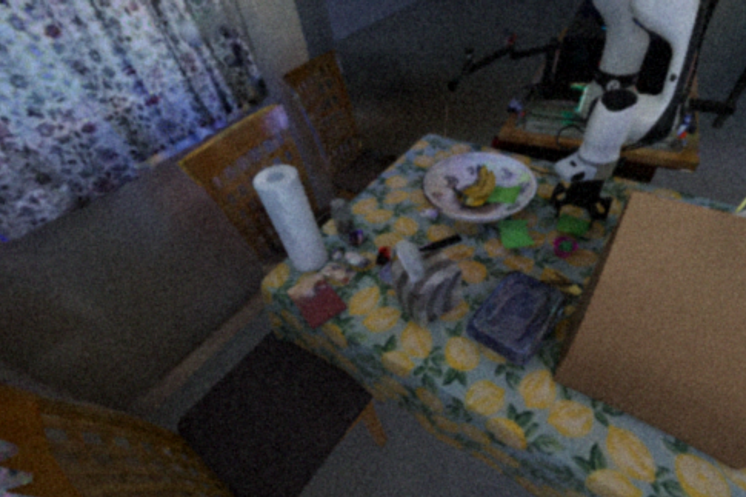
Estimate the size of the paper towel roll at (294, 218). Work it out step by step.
True span ≈ 28.4 cm
Edge pixels: (269, 167), (319, 267)
Apparent span = √((319 - 269)² + (267 - 167)²) = 112 px
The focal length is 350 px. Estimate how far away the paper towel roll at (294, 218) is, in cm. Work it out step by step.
Depth = focal length · true span / apparent span = 350 · 28.4 / 112 = 88.8 cm
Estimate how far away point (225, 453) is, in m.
0.92
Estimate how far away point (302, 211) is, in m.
0.83
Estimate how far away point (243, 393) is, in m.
1.03
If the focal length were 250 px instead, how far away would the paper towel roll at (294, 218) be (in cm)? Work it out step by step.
Depth = focal length · true span / apparent span = 250 · 28.4 / 112 = 63.4 cm
